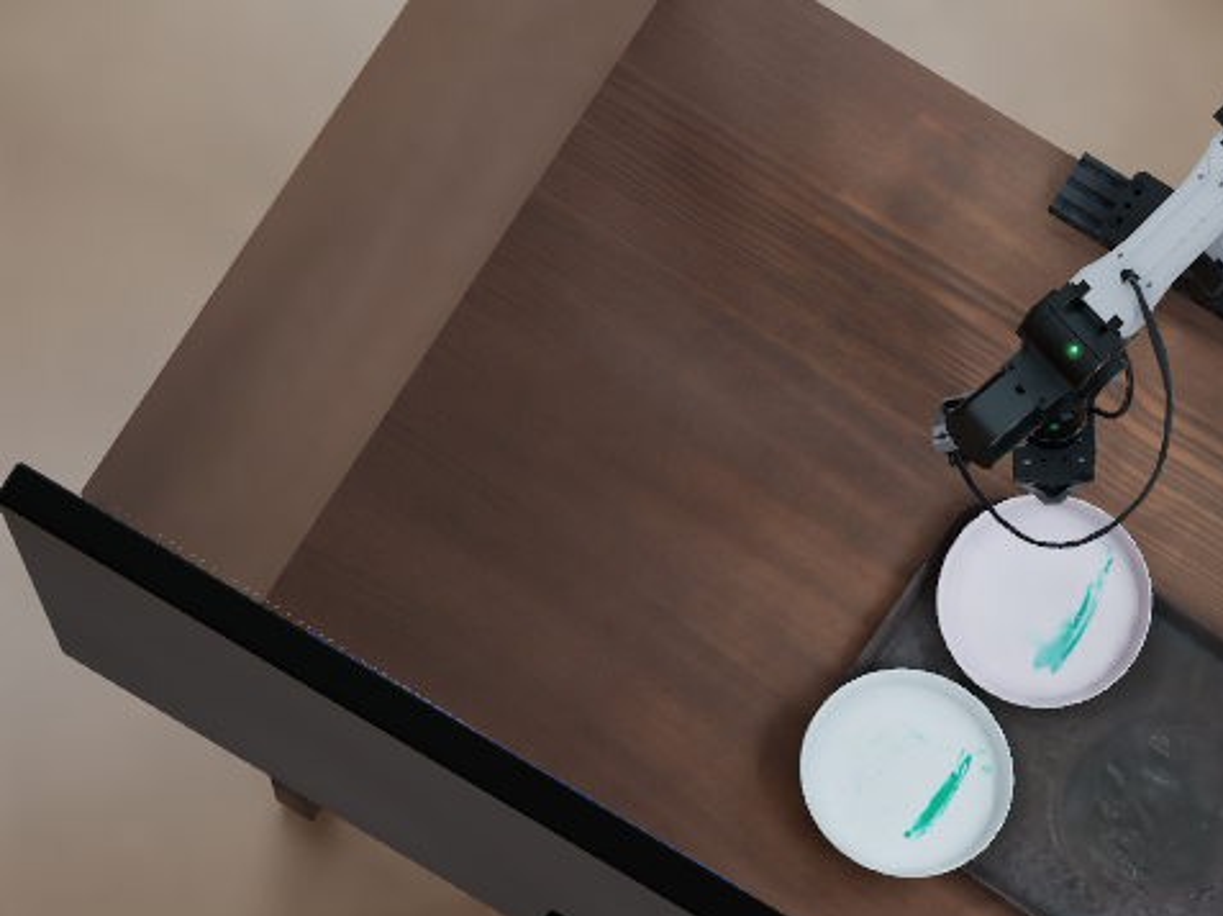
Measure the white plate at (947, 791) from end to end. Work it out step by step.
True size ≈ 18.4 cm
Edges: (799, 773), (1012, 773)
Apparent size = 1012 − 799 = 213 px
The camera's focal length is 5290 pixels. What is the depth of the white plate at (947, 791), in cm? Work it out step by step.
Depth = focal length × true size / apparent size = 5290 × 18.4 / 213 = 457.0 cm
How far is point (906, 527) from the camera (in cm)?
459.2
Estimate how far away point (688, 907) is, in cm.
330.4
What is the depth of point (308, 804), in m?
5.160
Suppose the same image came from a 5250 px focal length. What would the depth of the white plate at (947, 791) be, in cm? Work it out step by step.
Depth = focal length × true size / apparent size = 5250 × 18.4 / 213 = 453.5 cm
